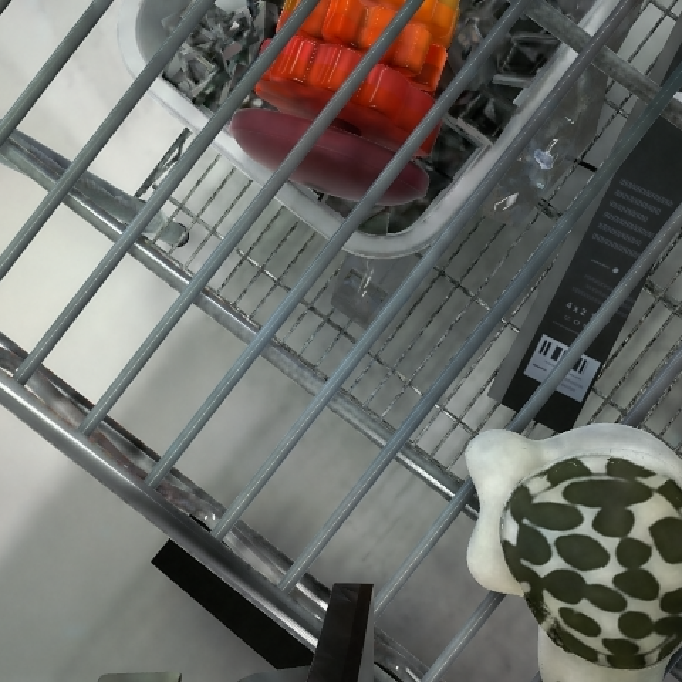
To get the tool pointing straight at pixel (327, 110), which way do I go and by how much? Give it in inches. Digits only. Use signs: + is left and down.
[2.2, -4.1]
To get the tool pointing straight at pixel (564, 620), which way do I go and by how much? Give it in inches. Digits only. Count left and down as positive.
[0.2, 0.2]
To get the tool pointing straight at pixel (449, 87), which way do I go and by how much? Give it in inches. Digits only. Count left and down as positive.
[1.1, -4.3]
What is the projected distance from the fingertips to pixel (449, 87) along the approach direction? Give it in inches. Digits only.
1.6
